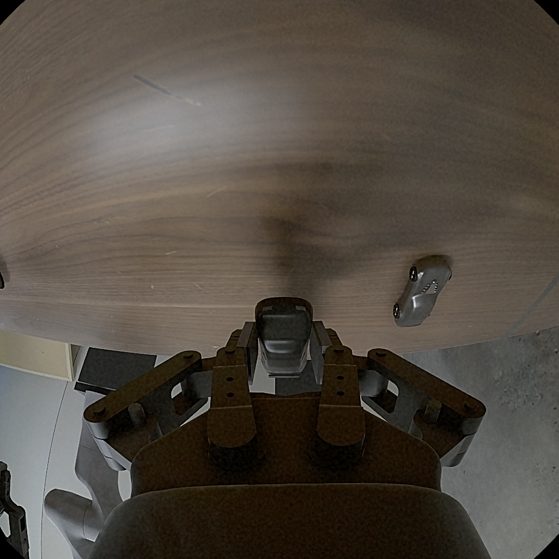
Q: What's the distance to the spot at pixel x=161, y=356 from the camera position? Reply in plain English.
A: About 1.138 m.
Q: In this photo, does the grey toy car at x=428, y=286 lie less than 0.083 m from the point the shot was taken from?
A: No
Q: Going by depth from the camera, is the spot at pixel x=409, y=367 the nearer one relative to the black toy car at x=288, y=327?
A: Yes
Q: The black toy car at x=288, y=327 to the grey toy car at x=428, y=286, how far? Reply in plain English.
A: I get 0.110 m.
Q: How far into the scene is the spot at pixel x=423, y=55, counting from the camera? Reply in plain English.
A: About 0.073 m from the camera.
